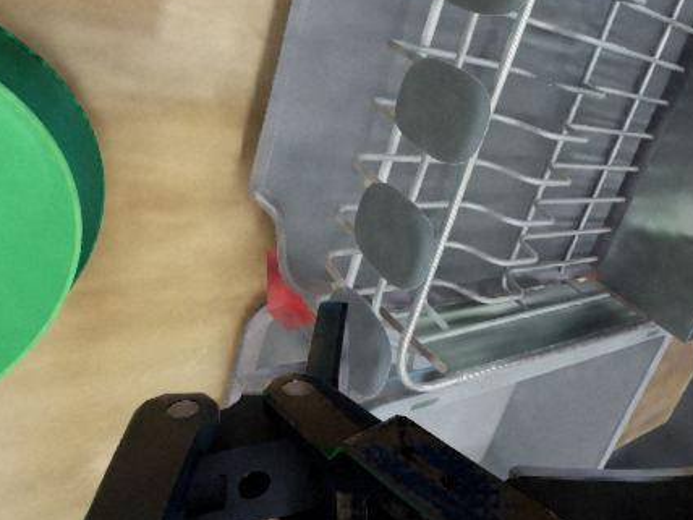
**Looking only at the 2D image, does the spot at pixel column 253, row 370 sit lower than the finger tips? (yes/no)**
yes

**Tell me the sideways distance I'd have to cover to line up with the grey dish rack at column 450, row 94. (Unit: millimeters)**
left by 8 mm

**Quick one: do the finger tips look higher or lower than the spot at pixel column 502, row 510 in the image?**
higher

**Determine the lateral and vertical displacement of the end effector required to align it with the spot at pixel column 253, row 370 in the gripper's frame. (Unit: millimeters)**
left by 122 mm, then down by 146 mm

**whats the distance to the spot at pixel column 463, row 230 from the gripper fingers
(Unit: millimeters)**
293 mm

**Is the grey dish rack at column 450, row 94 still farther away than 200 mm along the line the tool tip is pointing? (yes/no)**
no

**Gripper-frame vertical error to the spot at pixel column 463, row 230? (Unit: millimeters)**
down by 68 mm

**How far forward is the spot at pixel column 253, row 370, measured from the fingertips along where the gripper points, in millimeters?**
219 mm

